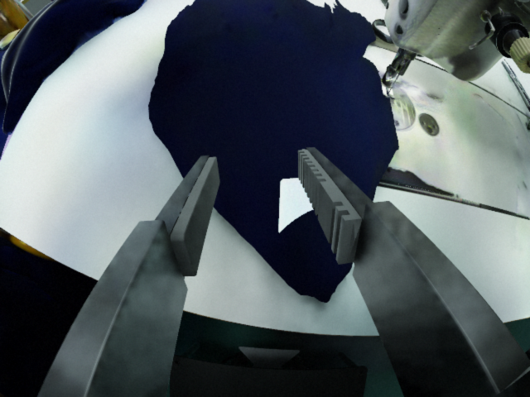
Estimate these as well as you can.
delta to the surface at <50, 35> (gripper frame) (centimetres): 30.6 to the left, 16.2 up and 21.3 forward
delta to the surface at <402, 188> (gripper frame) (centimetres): 10.9 to the right, 3.4 down and 5.0 forward
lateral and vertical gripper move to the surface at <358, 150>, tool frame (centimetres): 7.4 to the right and 1.1 down
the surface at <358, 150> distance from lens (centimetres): 16.4
